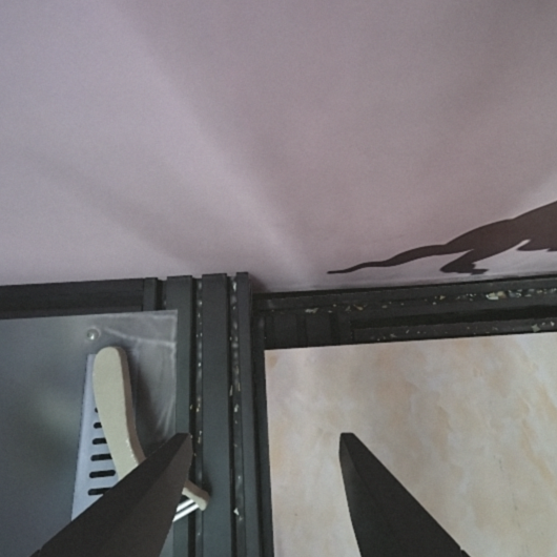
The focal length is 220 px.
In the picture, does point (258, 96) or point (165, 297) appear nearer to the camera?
point (258, 96)

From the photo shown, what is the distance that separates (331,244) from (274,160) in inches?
3.29

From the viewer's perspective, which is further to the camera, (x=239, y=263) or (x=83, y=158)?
(x=239, y=263)

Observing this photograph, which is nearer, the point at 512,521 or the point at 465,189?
the point at 465,189

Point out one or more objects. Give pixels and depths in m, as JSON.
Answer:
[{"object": "cream handled peeler", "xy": [117, 427], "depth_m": 0.138}]

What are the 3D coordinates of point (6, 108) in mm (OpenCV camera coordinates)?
(-75, -46, 68)

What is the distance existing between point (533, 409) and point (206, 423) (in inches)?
10.52

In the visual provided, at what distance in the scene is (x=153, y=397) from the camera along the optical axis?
163 millimetres

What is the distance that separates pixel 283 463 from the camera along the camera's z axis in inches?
5.93

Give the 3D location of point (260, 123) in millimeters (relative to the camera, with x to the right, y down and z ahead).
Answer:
(-6, -48, 77)

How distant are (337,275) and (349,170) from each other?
5.45 inches

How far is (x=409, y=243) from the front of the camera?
16.8 centimetres

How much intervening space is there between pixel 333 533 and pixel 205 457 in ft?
0.355

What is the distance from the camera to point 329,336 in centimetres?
19.3

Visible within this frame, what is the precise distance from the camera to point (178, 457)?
0.058 m

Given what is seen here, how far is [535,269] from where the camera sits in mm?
252

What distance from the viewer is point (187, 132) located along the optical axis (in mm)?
78

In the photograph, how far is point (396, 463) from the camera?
152mm
